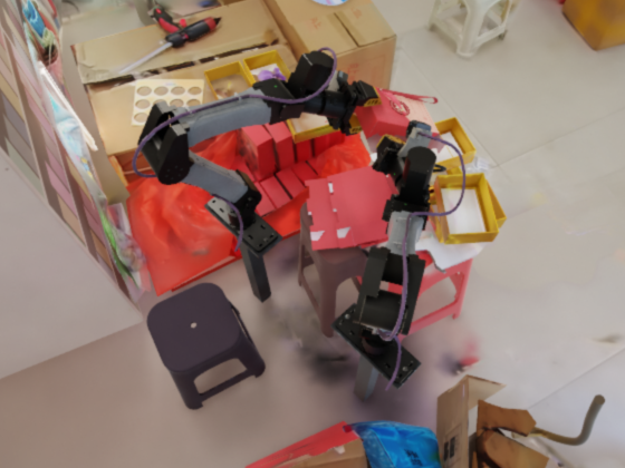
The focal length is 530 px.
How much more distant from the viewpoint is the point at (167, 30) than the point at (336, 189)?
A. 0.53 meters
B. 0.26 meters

A

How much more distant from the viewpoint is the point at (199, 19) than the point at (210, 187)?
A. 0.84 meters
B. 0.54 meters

A

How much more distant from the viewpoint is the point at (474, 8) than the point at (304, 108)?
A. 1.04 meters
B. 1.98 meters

A

